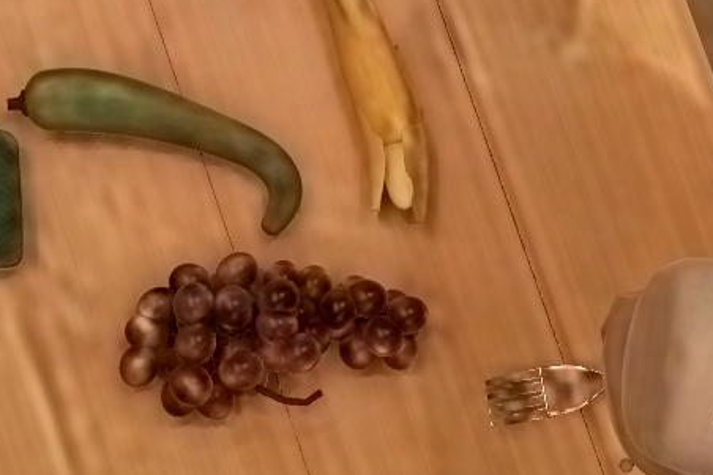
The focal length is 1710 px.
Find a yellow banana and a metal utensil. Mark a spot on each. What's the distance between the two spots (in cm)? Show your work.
Yellow banana: at (357, 41), depth ≈ 90.7 cm
Metal utensil: at (565, 381), depth ≈ 92.6 cm
Gap across the image ≈ 21.4 cm
Depth gap = 92.6 − 90.7 = 1.9 cm
Distance = √(gap across the image² + depth gap²) = √(21.4² + 1.9²) = 21.5 cm
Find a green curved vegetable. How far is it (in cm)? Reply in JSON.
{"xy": [68, 103], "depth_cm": 85.3}
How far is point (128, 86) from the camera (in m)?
0.867
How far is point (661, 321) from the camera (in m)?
0.602
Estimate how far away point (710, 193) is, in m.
0.979
